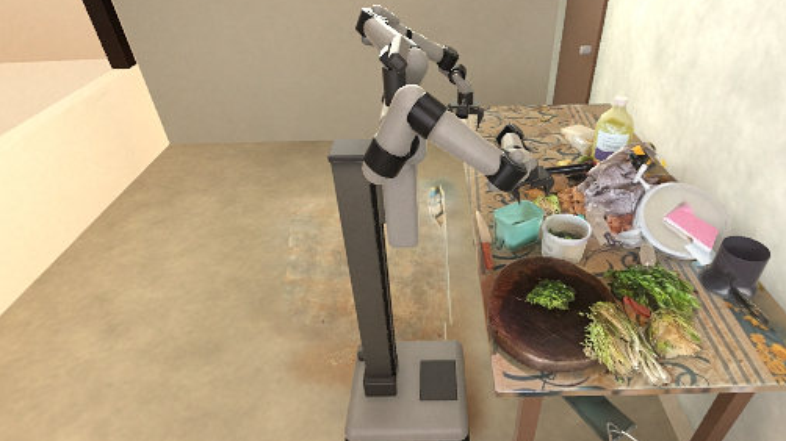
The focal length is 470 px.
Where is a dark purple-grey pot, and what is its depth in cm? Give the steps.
Pixel: (752, 258)
Opposite edges: (723, 296), (746, 238)
Apparent span = √((746 − 723)² + (296 − 238)²) = 62 px
Real span ≈ 19.0 cm
Distance from the camera = focal length × real span ÷ apparent span = 470 × 19.0 ÷ 62 = 144.0 cm
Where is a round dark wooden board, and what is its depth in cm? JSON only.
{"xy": [506, 315], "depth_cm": 125.4}
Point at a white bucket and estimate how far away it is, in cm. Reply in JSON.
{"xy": [553, 249], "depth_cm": 146.3}
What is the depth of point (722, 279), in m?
1.353
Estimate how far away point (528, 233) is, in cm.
152.0
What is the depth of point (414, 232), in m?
1.358
